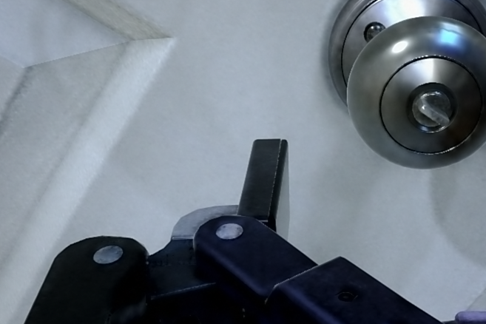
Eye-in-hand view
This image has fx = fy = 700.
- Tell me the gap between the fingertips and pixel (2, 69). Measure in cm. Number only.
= 20.2
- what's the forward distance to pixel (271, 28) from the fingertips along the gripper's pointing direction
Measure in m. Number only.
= 0.114
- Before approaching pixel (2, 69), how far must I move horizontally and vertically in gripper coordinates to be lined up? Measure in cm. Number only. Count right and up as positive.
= [-16.5, -1.3]
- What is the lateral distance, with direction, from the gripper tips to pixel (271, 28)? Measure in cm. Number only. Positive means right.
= -5.6
